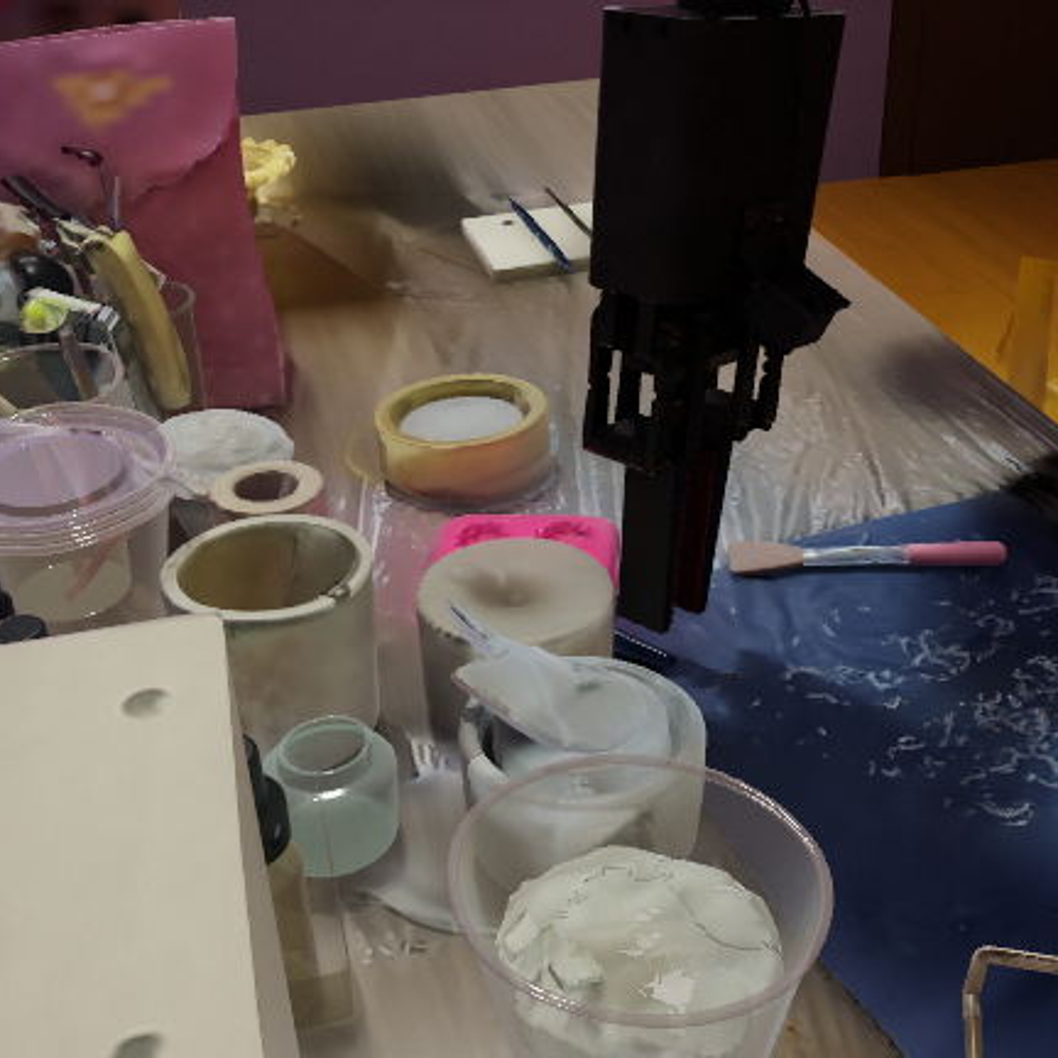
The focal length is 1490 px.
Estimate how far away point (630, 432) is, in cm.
55.0
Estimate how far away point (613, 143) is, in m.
0.501
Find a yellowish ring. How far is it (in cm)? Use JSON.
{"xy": [478, 473], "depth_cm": 73.9}
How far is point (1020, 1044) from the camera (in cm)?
44.5
